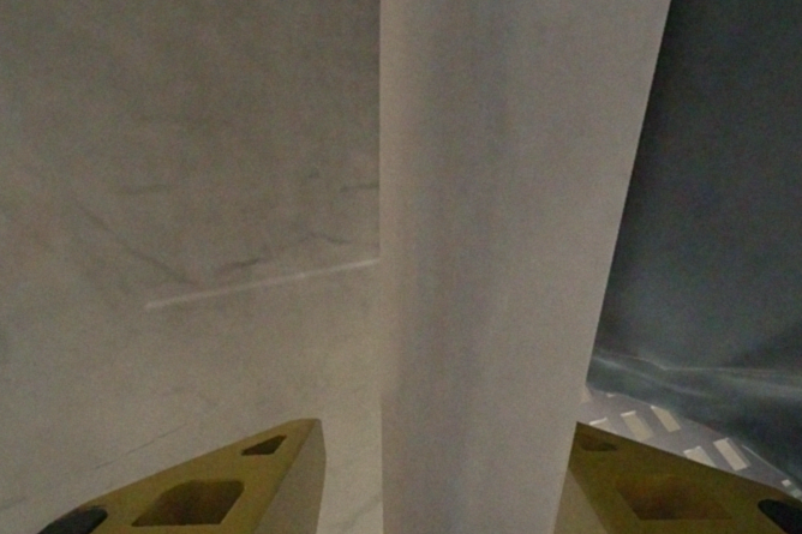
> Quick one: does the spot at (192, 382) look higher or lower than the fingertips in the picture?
higher
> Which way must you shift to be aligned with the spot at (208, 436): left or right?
left
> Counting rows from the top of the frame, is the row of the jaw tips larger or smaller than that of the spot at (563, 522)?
smaller
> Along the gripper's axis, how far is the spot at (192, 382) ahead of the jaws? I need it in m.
0.04 metres
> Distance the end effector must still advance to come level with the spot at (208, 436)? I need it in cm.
4 centimetres
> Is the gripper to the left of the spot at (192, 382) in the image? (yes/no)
no
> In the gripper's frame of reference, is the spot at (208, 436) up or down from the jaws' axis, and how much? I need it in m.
0.05 metres down
